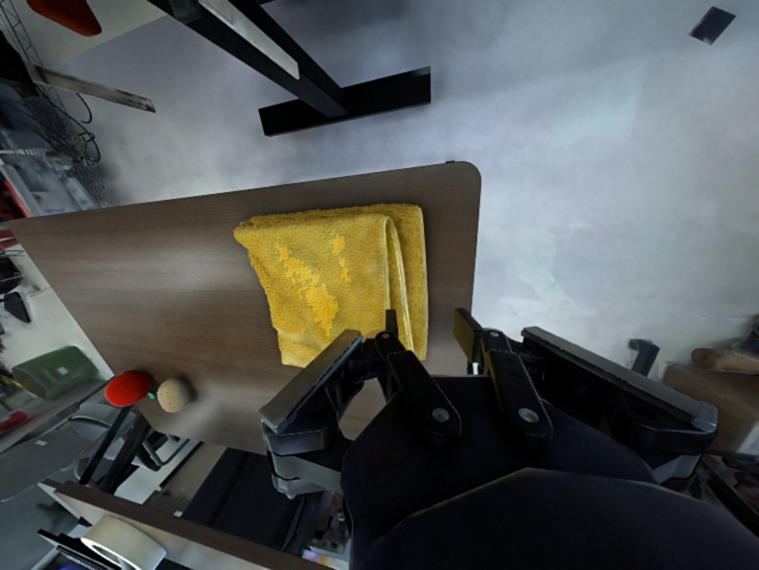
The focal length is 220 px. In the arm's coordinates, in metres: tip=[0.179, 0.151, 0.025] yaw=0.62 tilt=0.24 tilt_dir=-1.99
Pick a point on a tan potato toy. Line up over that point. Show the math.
Tan potato toy: at (169, 399)
Going straight down, the gripper lands at: (425, 291)
Error right in the picture ≈ -0.384 m
Error up in the picture ≈ -0.206 m
Picture right, in the arm's axes = (cos(yaw), sin(yaw)) = (cos(0.62), sin(0.62)) = (0.814, 0.581)
Picture up, in the arm's axes = (-sin(yaw), cos(yaw)) = (-0.581, 0.814)
Move = error right × picture right + error up × picture up = -0.384 × (0.814, 0.581) + (-0.206) × (-0.581, 0.814) = (-0.193, -0.391) m
Goal = tip + move = (0.179, 0.151) + (-0.193, -0.391) = (-0.014, -0.240) m
Distance to move = √((-0.193)² + (-0.391)²) = 0.436 m
Lined up to begin with (within 0.02 m)? 0.436 ≥ 0.02, so no
